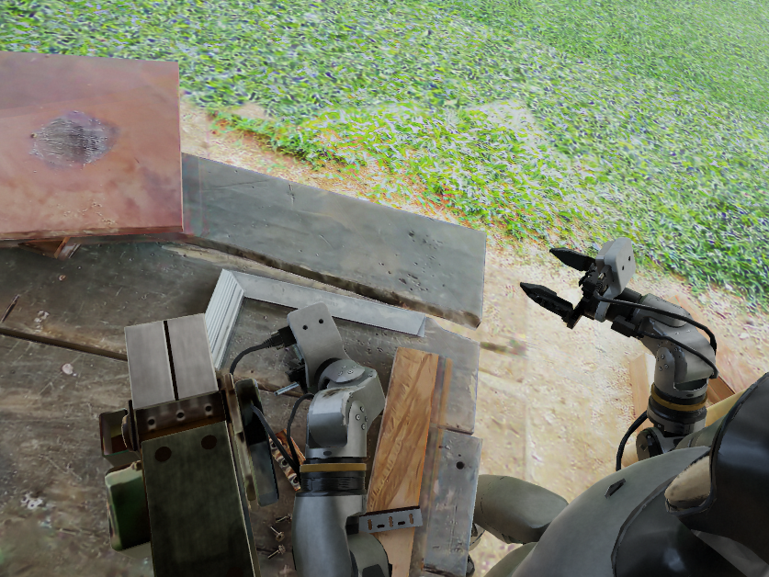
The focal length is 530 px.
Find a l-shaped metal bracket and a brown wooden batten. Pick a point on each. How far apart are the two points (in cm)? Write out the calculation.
L-shaped metal bracket: at (285, 294), depth ≈ 77.3 cm
Brown wooden batten: at (411, 385), depth ≈ 72.3 cm
Offset in the image plane ≈ 22.4 cm
Depth offset = 77.3 − 72.3 = 5.0 cm
Straight-line distance = √(offset in the image plane² + depth offset²) = √(22.4² + 5.0²) = 23.0 cm
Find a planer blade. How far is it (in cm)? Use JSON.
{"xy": [377, 524], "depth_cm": 61.9}
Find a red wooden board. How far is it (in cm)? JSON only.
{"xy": [10, 118], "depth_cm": 75.3}
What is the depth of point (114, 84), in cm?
82.8
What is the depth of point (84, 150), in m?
0.752
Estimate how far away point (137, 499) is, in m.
0.496
